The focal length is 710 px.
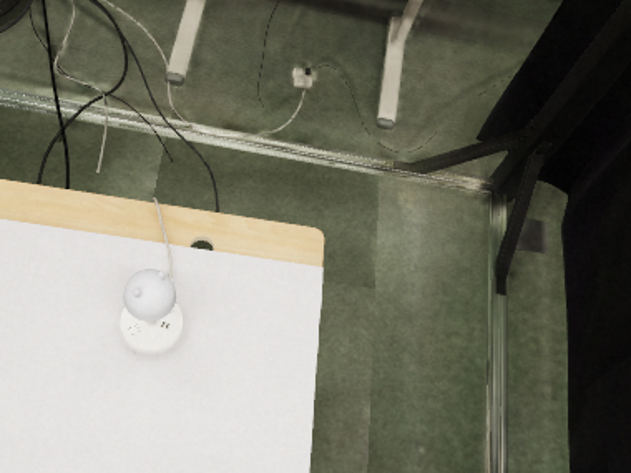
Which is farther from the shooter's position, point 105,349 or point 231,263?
point 231,263

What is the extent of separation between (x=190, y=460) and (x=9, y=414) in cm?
32.1

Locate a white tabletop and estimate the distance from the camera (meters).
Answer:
[19, 387], 1.248 meters

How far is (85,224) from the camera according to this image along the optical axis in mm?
1441

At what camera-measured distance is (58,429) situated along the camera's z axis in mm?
1228

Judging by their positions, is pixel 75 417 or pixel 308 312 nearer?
pixel 75 417

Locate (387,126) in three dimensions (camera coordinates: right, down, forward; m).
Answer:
(0.244, -0.372, 2.420)

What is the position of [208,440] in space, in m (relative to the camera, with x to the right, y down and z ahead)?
(-0.192, 0.365, 1.267)

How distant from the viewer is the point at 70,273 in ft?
4.476

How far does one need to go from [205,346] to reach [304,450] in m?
0.270

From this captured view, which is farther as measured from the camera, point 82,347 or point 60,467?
point 82,347

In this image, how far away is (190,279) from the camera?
4.611 ft

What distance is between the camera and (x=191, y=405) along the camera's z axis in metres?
1.290

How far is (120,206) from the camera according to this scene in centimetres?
147.5

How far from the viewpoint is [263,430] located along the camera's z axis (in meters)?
1.294

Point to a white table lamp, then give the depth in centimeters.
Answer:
[146, 332], 130.7 centimeters

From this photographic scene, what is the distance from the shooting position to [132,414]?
1.263 m

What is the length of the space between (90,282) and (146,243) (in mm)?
135

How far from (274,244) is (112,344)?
0.391m
